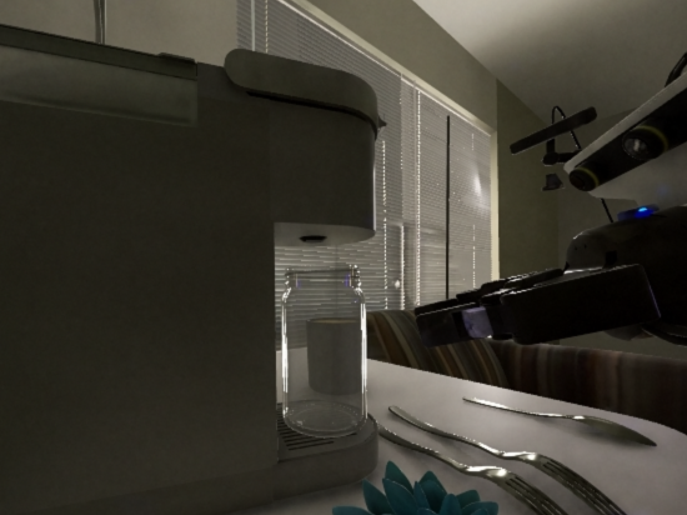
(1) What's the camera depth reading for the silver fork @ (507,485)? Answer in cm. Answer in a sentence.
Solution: From the lens, the silver fork @ (507,485) is about 20.0 cm away.
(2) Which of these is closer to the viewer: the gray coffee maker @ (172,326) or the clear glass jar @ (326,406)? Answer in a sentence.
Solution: When the gray coffee maker @ (172,326) and the clear glass jar @ (326,406) are compared by distance to the camera, the closer is the gray coffee maker.
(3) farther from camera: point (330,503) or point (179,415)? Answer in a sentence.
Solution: Measured from the camera, the farther of point (330,503) and point (179,415) is point (330,503).
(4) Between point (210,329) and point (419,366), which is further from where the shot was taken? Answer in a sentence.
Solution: In this photo, of point (419,366) and point (210,329), the more distant one is point (419,366).
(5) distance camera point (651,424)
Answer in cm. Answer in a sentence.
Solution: In this image, the depth of point (651,424) is roughly 36.3 cm.
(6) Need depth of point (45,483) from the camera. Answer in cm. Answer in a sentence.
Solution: The camera is separated from point (45,483) by 12.4 cm.
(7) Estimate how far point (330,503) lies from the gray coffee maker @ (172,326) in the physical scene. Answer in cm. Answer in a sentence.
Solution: The direct distance between the gray coffee maker @ (172,326) and point (330,503) works out to 16.1 cm.
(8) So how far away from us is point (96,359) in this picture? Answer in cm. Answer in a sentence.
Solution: From where the picture was taken, point (96,359) is about 14.4 cm away.
